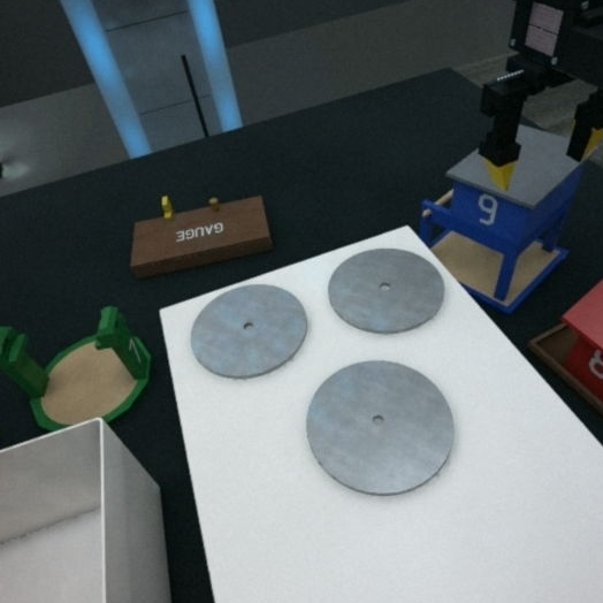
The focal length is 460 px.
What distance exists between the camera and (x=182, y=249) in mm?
713

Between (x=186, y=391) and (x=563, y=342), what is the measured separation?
43.0 centimetres

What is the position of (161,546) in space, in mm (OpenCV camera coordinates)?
(-133, 232, 439)

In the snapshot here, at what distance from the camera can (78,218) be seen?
2.843 ft

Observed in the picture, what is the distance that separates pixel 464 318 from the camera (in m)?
0.411

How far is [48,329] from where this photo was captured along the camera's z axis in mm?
677

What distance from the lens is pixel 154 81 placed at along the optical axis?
1.061m

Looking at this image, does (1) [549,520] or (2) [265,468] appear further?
(2) [265,468]

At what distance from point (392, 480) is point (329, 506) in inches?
1.86

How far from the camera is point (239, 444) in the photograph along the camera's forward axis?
0.357 metres

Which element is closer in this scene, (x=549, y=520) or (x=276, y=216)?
(x=549, y=520)

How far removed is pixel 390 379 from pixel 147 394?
0.337 m

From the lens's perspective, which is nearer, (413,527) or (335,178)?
(413,527)

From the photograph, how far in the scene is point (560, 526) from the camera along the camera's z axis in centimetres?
29.1

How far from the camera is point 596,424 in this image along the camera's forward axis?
1.569 ft

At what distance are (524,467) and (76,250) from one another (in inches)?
29.62

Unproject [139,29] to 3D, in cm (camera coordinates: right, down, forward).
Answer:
(-34.4, -57.9, 98.4)

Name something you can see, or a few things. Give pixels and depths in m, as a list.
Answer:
- white box (542, 567): 0.277 m
- disc (365, 464): 0.329 m
- round green container (115, 378): 0.590 m
- brown box (233, 236): 0.718 m
